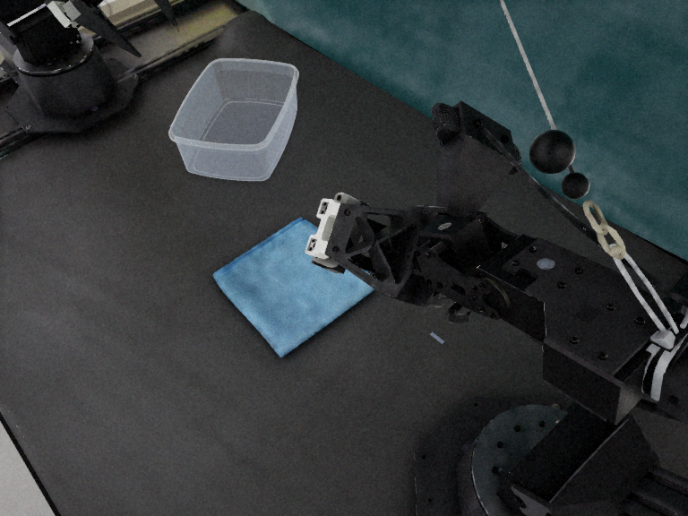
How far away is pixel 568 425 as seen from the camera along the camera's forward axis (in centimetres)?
44.3

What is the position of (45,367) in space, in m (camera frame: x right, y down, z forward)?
(-0.345, 0.127, 0.671)

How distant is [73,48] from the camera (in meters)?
0.915

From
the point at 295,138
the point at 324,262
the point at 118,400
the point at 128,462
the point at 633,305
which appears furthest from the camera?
the point at 295,138

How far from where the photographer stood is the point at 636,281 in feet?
2.342

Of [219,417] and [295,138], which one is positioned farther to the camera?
[295,138]

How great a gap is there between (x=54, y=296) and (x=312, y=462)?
1.305ft

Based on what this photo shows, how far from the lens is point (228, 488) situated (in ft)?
1.894

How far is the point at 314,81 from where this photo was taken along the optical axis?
99.9 cm

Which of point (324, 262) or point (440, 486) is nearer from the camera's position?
point (324, 262)

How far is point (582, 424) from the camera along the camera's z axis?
0.443 meters

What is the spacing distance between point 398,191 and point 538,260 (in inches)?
19.23

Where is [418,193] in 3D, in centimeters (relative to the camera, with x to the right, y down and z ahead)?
(10.6, -9.1, 82.2)

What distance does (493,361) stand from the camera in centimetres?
65.4

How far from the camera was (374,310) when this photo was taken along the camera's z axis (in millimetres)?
702

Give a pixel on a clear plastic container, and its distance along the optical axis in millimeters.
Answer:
(245,97), 972 millimeters

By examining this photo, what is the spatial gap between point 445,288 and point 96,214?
60.5cm

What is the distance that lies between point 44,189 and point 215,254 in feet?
0.996
